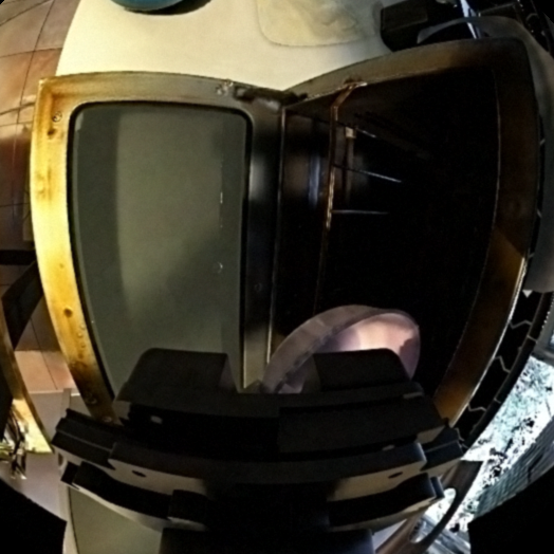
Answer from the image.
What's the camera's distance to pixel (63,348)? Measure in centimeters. 15.0
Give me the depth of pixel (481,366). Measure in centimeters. 8.6
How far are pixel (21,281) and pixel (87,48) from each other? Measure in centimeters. 60.7
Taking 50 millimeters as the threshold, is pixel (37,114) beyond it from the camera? yes
